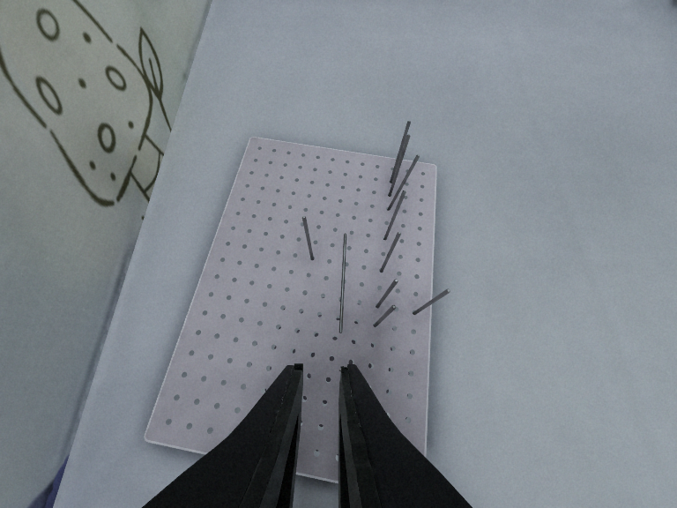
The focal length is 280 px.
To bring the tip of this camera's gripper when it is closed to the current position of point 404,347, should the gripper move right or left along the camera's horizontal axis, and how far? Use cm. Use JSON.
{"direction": "right", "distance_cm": 3.8}

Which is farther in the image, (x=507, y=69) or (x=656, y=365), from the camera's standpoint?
(x=507, y=69)

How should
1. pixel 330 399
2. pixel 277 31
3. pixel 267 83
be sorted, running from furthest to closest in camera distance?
pixel 277 31 > pixel 267 83 > pixel 330 399

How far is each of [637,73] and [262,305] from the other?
351 mm

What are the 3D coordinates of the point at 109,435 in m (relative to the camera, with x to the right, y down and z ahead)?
(-0.110, 0.087, 0.136)

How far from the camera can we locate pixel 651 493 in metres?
0.13

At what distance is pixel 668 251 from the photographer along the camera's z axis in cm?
17.6

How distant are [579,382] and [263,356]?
0.539ft

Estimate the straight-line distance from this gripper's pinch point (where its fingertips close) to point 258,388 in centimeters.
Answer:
5.8

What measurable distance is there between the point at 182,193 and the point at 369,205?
0.12 m

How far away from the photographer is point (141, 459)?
0.435 feet

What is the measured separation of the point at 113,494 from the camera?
0.13 meters

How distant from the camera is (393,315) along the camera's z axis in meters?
0.15

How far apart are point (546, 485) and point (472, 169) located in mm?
179

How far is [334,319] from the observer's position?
5.72 inches

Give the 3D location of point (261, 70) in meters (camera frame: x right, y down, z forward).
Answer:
(-0.063, -0.150, 0.231)

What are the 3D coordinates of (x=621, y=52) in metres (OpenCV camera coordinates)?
(0.245, -0.175, 0.245)

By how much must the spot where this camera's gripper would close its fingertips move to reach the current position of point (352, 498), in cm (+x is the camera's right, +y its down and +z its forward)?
(0.8, 0.0, -4.4)

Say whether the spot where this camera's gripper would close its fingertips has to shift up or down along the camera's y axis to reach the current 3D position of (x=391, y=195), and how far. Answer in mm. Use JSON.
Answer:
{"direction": "up", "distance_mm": 77}

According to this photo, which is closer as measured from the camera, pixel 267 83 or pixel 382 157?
pixel 382 157

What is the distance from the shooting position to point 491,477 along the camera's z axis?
0.13 metres

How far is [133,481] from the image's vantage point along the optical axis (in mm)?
130

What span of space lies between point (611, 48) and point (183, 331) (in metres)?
0.40

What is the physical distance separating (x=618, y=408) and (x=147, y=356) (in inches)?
9.63

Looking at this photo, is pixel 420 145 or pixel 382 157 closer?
pixel 382 157

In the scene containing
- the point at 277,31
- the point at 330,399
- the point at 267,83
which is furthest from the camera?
the point at 277,31

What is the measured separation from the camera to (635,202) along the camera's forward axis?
189 millimetres
